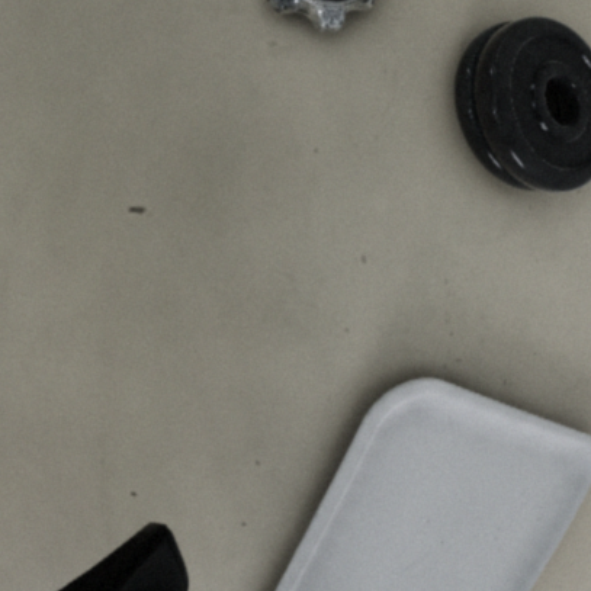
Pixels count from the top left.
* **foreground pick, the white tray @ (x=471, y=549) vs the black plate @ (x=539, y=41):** The black plate
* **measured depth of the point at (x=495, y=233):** 22 centimeters
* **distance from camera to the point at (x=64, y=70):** 16 centimeters
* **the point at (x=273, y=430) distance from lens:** 21 centimeters
